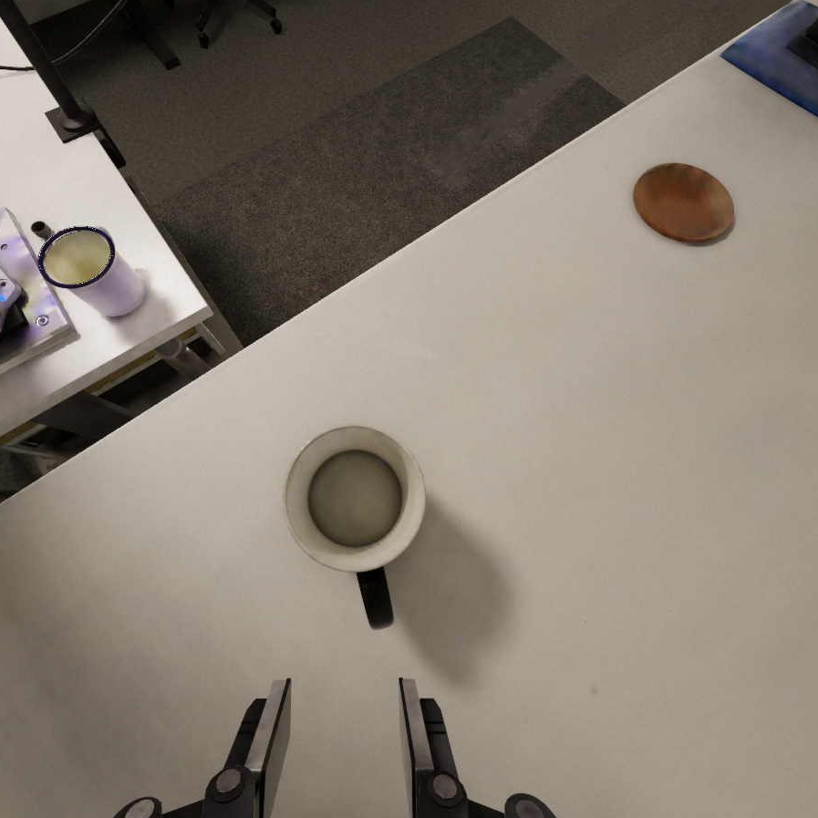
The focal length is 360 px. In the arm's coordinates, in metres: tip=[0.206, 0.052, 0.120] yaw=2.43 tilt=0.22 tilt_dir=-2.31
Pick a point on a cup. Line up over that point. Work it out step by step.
Cup: pixel (364, 506)
Where the gripper would land: (351, 598)
Error right in the picture ≈ 0.010 m
Error up in the picture ≈ 0.071 m
Picture right, in the arm's axes = (cos(yaw), sin(yaw)) = (cos(2.43), sin(2.43)) = (-0.757, 0.653)
Picture up, in the arm's axes = (-sin(yaw), cos(yaw)) = (-0.653, -0.757)
Move = error right · picture right + error up · picture up = 0.010 · (-0.757, 0.653) + 0.071 · (-0.653, -0.757) = (-0.054, -0.047) m
Target = tip + move = (0.206, 0.052) + (-0.054, -0.047) = (0.152, 0.005) m
Length of the move = √((-0.054)² + (-0.047)²) = 0.072 m
Lined up before the move (within 0.02 m)? 0.072 ≥ 0.02, so no
